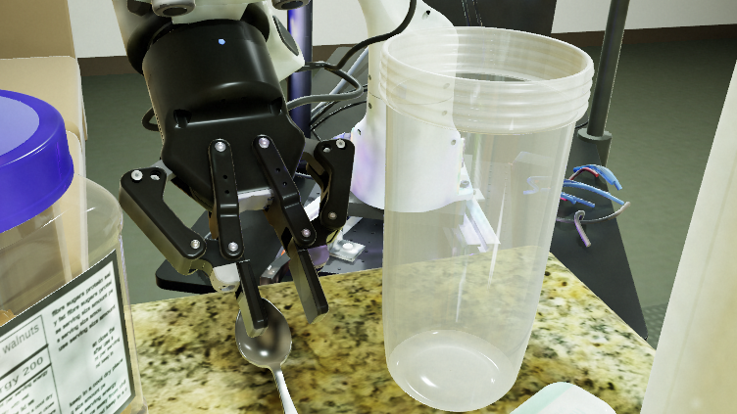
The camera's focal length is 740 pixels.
| estimated 3D distance, the spot at pixel (603, 266) to the clear tall cup at (485, 153) (m) | 0.73 |
| depth diff the spot at pixel (343, 298) - the spot at pixel (215, 133) (m) | 0.08 |
| Euclidean the spot at pixel (608, 149)–the spot at pixel (215, 133) (m) | 1.12 |
| the clear tall cup at (485, 153) distance from lens (m) | 0.32 |
| lens-to-spot at pixel (62, 158) distance (m) | 0.29 |
